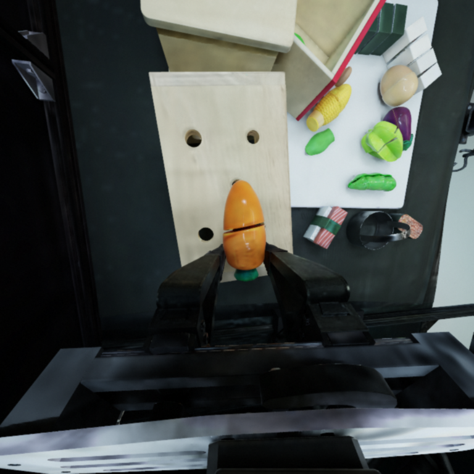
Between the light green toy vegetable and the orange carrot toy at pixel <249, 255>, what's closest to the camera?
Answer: orange carrot toy
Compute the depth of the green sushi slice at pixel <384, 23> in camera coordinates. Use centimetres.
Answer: 24.5
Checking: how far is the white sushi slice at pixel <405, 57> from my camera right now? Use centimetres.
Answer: 26.6
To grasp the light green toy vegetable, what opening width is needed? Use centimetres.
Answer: 3.5
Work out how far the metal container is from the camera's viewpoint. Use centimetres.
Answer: 29.0
